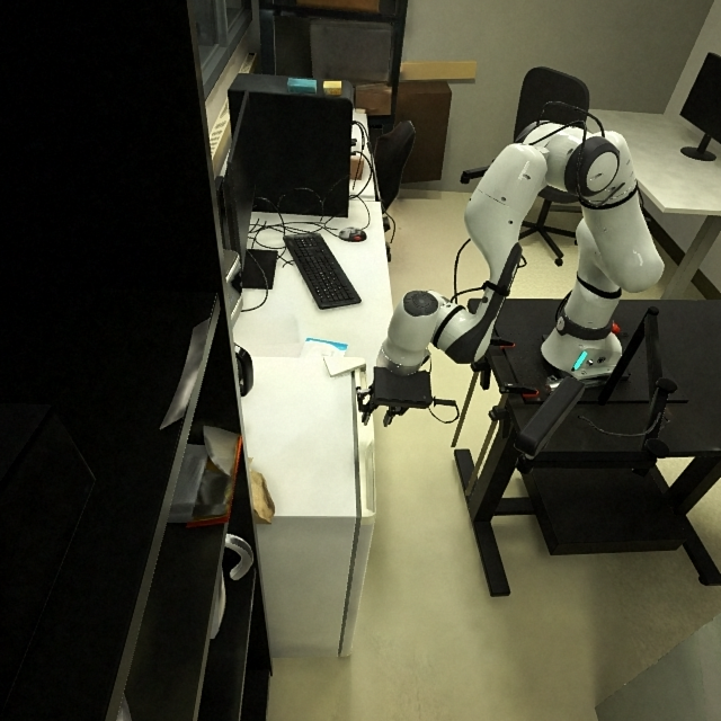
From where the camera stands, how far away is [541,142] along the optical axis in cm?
99.2

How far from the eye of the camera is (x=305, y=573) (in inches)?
49.23

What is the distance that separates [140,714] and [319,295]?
1389 millimetres

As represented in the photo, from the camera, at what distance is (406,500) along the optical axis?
2.10 m

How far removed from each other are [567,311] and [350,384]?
0.59 meters

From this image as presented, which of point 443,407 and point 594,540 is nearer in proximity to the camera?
point 594,540

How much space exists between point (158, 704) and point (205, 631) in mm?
82

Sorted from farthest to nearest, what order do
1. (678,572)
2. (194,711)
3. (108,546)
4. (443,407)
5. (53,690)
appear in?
(443,407)
(678,572)
(194,711)
(108,546)
(53,690)

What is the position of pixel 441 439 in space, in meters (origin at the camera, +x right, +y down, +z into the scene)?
(0.358, 0.353, 2.337)

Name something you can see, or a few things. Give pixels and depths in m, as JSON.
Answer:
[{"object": "black keyboard", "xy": [313, 268], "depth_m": 1.920}, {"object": "curved white handle", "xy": [236, 545], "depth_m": 0.905}, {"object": "long white panel", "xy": [365, 444], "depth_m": 1.223}]

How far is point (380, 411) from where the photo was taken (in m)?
2.43

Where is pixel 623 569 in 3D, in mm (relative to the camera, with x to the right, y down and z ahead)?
(977, 776, 1955)

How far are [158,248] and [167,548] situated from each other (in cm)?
38.3

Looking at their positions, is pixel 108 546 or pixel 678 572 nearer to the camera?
pixel 108 546

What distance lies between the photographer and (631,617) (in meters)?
1.83

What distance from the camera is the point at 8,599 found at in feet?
0.98

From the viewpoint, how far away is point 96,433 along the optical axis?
466 mm

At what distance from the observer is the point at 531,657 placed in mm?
1707
